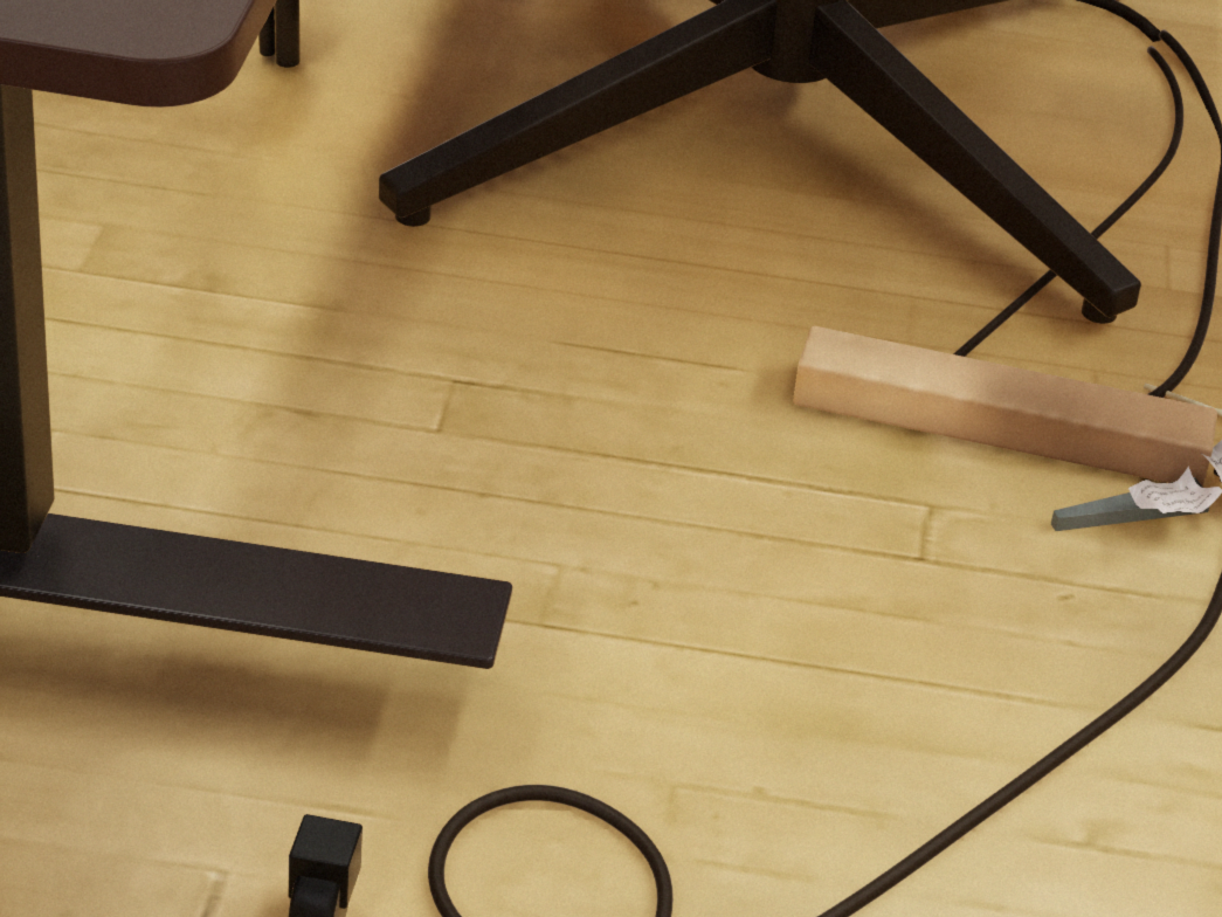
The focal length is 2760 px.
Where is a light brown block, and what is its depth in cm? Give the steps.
Location: (870, 369)
Endpoints: (798, 364), (1212, 450)
Size in the image = sqrt((1212 - 798)**2 + (450 - 364)**2) = 423 px
Physical size ~ 27.9 cm
Distance from the camera = focal length * physical size / size in the image = 2760 * 27.9 / 423 = 182.0 cm
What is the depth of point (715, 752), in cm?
160.2
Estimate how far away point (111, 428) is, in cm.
177.5
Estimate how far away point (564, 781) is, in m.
1.571
